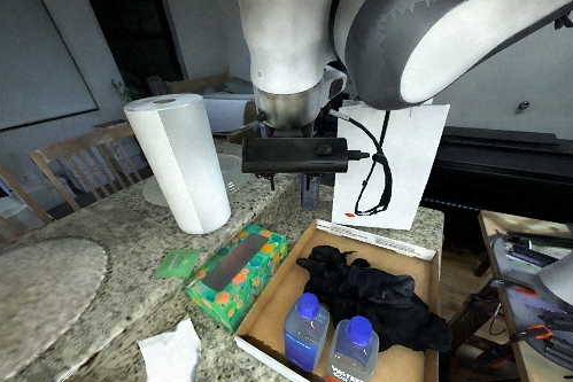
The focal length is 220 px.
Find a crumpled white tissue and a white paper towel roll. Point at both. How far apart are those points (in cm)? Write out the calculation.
Crumpled white tissue: pixel (173, 351), depth ≈ 42.3 cm
White paper towel roll: pixel (190, 186), depth ≈ 45.3 cm
Gap across the image ≈ 32.6 cm
Depth gap = 45.3 − 42.3 = 3.0 cm
Total distance = √(gap across the image² + depth gap²) = √(32.6² + 3.0²) = 32.7 cm
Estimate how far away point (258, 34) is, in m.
0.20
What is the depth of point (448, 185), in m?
1.48
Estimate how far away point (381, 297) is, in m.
0.45
